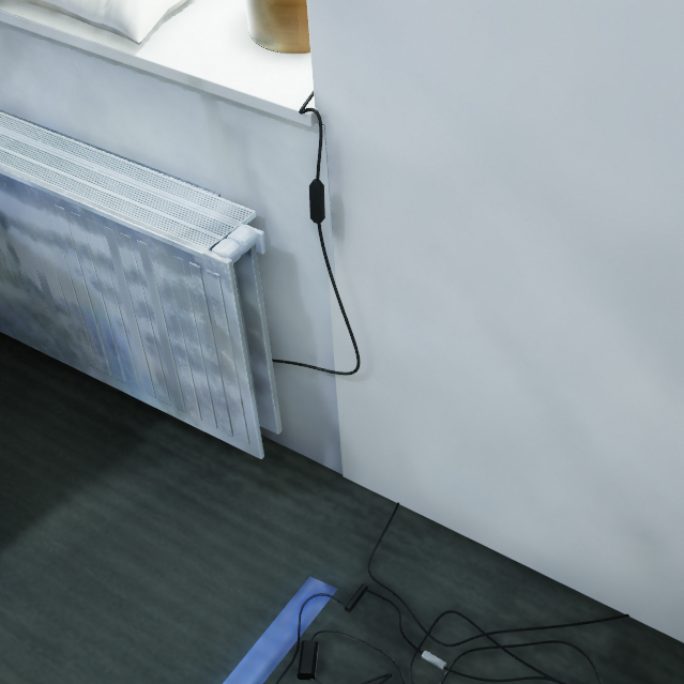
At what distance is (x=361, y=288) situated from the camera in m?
1.661

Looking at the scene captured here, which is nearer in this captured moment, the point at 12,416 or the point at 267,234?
the point at 267,234

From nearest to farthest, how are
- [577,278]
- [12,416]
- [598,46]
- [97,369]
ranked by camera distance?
[598,46]
[577,278]
[97,369]
[12,416]

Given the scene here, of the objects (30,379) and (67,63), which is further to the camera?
(30,379)

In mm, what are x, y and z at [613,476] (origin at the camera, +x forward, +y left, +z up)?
(1600, -376, -186)

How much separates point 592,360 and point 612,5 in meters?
0.487

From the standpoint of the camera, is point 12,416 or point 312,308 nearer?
point 312,308

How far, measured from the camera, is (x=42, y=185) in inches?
68.58

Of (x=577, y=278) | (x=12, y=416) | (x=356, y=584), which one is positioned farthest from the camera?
(x=12, y=416)

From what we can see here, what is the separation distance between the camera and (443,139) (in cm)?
139.8

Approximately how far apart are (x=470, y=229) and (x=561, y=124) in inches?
8.69

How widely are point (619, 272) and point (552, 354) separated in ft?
0.616

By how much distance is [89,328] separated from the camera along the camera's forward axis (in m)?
1.943

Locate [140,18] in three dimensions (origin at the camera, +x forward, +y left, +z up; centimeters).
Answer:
(159.5, 27.7, 44.5)

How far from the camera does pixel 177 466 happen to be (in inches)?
80.48

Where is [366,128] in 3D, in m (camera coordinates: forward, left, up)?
(1.460, -0.031, 0.269)

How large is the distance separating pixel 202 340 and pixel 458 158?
1.790ft

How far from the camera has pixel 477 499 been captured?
181.8 centimetres

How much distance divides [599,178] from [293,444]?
90.9cm

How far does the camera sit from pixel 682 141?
121.0 cm

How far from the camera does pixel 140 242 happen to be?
5.516 feet

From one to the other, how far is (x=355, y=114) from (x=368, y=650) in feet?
2.680

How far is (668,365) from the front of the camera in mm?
1415
